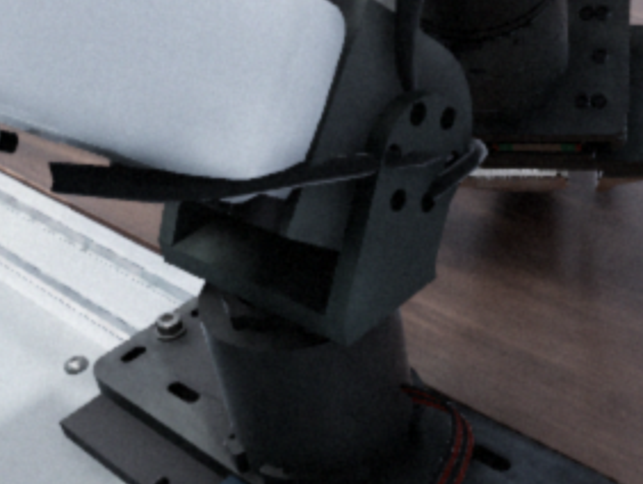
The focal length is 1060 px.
Measure how far pixel [215, 231] and pixel [53, 206] are from each other. Answer in centimetres.
24.8 cm
Taking depth into account, what's the distance between pixel [142, 384] and pixel [532, 74]? Answer in centimetres.
18.1 cm
Can you tell me whether pixel [142, 384] or pixel [391, 462] is closer to the camera?
Pixel [391, 462]
Is pixel [532, 74] farther from the camera than pixel [352, 147]?
Yep
What's the range from the camera to pixel [215, 231]? Answer in centimetres.
33.7 cm
How far is pixel [53, 206] from me, looking through this camera? Answer in centimetres.
56.0 cm
So how far away from us is pixel [555, 316] in this picture? Answer in centimetres.
41.6 cm
